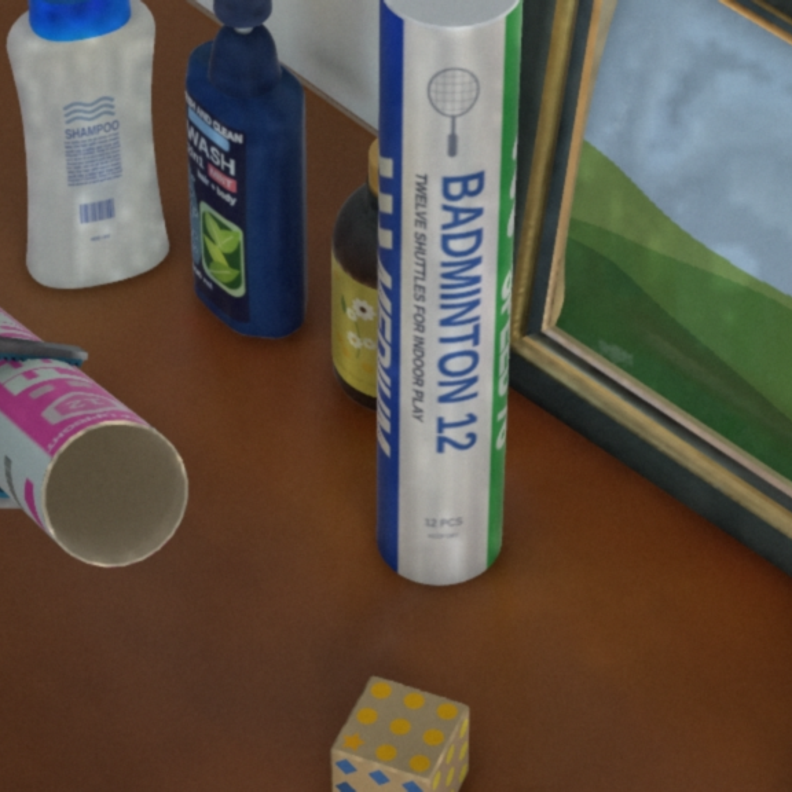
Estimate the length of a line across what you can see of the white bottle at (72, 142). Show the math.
True size: about 7.2 cm
Endpoints: (24, 146), (152, 138)
Size in the image = sqrt((152 - 24)^2 + (146 - 138)^2) = 128 px
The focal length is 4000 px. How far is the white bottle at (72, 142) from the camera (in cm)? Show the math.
Distance from the camera = focal length * true size / size in the image = 4000 * 7.2 / 128 = 225.0 cm
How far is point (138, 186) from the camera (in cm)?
227.9
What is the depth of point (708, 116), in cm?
209.3
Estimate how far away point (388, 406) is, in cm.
208.7
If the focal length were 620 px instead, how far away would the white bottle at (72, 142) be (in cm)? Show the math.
Distance from the camera = focal length * true size / size in the image = 620 * 7.2 / 128 = 34.9 cm
